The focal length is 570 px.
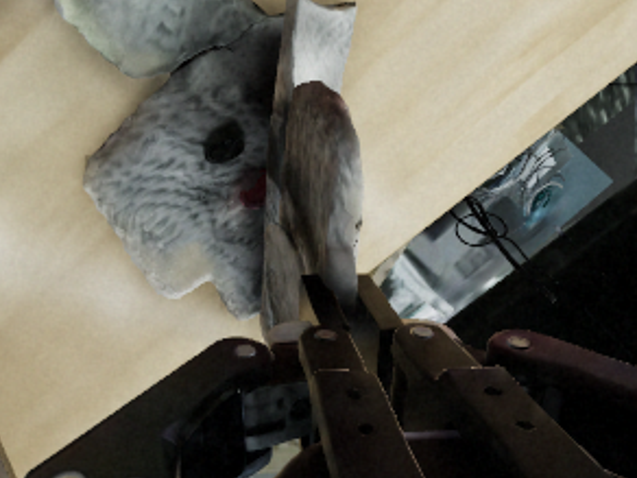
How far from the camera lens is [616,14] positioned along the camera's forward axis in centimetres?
31.9

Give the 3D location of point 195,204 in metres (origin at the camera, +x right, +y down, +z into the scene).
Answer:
(-0.055, -0.014, 0.236)

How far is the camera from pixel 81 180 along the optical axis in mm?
208

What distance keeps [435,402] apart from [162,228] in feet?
0.52

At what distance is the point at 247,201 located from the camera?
251 millimetres

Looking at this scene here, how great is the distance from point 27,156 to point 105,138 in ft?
0.10

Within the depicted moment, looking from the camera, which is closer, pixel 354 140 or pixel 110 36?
pixel 354 140

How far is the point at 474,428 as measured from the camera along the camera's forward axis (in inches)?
3.70

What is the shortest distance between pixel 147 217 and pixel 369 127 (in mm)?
112

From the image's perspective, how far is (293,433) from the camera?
0.12m

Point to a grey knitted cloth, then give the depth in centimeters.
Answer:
[278,142], 19.5 centimeters

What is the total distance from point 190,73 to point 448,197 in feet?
0.62

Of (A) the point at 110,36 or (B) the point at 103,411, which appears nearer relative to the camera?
(A) the point at 110,36

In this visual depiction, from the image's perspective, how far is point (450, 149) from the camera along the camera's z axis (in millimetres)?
318

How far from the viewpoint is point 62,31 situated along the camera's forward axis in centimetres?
17.3

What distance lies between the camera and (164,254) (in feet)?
0.81

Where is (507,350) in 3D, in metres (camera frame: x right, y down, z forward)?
(0.036, 0.023, 0.125)
